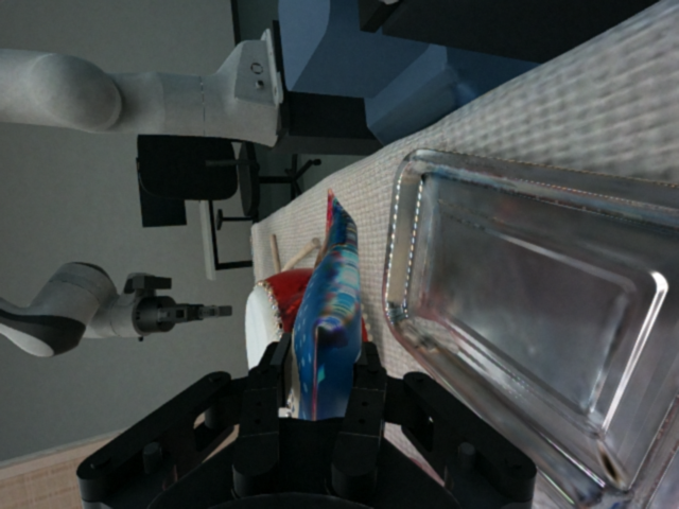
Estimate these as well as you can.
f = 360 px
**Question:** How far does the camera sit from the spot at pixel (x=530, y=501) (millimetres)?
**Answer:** Its depth is about 101 mm.

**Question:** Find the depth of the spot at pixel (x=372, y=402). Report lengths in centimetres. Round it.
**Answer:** Maybe 12 cm.

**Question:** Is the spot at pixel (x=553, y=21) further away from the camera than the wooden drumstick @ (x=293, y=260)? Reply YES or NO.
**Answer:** NO

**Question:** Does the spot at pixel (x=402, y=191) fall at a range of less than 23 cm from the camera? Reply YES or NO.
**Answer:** NO

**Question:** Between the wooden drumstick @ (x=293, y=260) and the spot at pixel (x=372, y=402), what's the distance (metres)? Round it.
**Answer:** My estimate is 0.58 m.

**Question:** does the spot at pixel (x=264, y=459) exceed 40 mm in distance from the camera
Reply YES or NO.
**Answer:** YES

